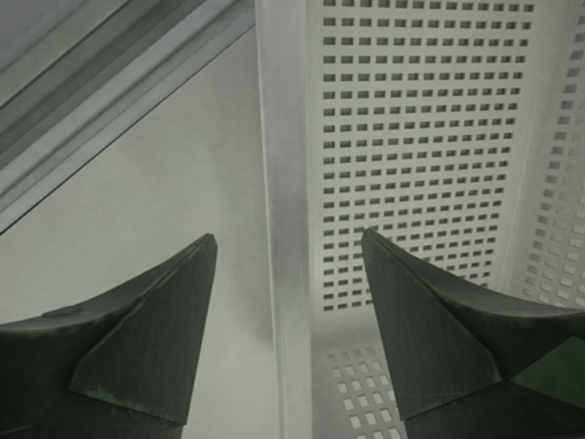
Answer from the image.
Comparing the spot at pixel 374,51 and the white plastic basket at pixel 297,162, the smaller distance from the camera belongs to the white plastic basket at pixel 297,162.
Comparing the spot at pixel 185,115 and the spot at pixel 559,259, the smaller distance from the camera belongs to the spot at pixel 185,115.
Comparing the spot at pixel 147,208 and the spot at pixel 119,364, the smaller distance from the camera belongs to the spot at pixel 119,364.
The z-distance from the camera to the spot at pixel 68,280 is 0.239 metres.
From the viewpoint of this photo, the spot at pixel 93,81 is 0.235 metres away.
